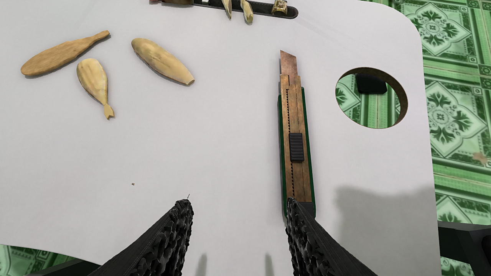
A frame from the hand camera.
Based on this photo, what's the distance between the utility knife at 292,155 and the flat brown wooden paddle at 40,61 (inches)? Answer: Roughly 12.2 inches in a straight line.
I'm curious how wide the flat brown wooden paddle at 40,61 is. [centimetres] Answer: Close to 2.6 centimetres.
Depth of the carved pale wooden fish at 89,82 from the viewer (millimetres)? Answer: Close to 215 millimetres.
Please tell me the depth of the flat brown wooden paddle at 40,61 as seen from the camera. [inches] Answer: The depth is 8.9 inches.
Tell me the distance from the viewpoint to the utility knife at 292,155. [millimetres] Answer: I'd say 178 millimetres.
